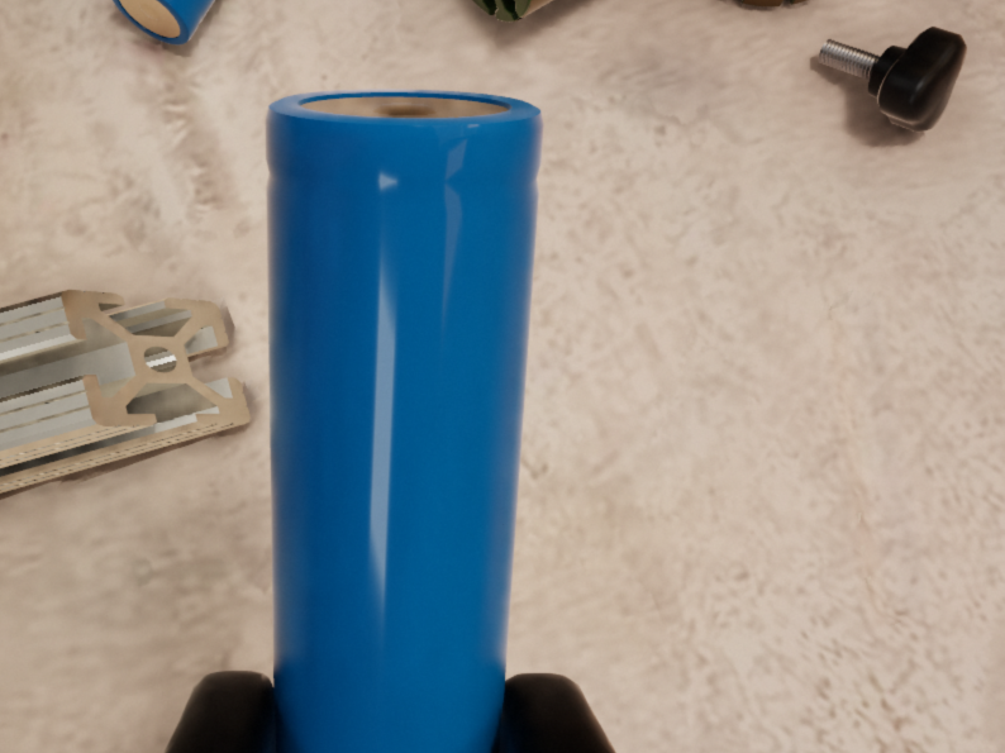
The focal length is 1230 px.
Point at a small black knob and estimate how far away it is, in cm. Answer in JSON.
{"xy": [917, 95], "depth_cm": 23.1}
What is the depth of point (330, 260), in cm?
7.8
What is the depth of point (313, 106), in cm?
8.2
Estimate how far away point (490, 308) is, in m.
0.079
